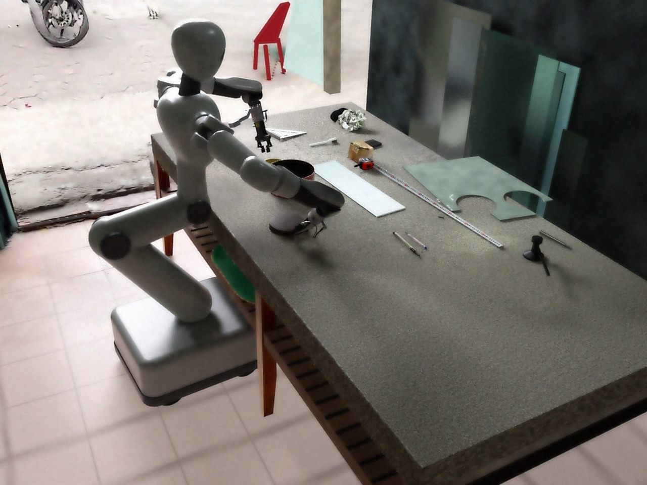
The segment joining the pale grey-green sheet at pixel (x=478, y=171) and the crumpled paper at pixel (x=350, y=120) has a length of 0.78 m.
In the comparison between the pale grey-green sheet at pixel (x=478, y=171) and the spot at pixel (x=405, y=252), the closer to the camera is the spot at pixel (x=405, y=252).
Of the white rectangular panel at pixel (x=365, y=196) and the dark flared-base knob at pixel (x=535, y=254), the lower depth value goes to the dark flared-base knob.
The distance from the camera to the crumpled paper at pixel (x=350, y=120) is 3.54 m.
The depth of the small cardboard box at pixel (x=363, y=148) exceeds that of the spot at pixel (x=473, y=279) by 0.79 m.
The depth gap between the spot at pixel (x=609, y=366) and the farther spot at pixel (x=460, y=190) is 0.97 m.
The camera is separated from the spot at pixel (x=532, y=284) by 2.35 m.
